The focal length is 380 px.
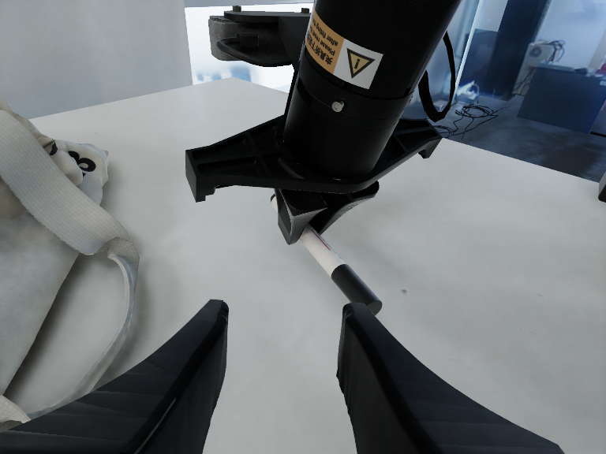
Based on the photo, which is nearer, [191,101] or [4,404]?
[4,404]

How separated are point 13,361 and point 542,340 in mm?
329

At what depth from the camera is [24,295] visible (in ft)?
0.742

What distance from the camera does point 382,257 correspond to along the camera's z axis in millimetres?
325

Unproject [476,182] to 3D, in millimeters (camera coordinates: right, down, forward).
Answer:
(211, -54, 456)

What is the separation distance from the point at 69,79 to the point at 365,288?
1.956 feet

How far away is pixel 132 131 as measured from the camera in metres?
0.514

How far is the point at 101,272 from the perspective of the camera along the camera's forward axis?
0.940 feet

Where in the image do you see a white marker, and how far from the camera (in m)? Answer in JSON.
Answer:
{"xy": [316, 241], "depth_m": 0.260}

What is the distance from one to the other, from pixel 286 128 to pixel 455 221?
244 millimetres

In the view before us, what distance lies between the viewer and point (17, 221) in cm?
28.1

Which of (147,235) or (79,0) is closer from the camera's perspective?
(147,235)

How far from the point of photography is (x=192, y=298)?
10.67 inches

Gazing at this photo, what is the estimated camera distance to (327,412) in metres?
0.208

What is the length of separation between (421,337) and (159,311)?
181mm

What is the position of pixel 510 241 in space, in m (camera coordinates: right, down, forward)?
(0.197, 0.014, 0.357)

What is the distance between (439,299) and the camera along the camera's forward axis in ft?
0.943

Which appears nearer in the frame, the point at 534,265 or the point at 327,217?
the point at 327,217
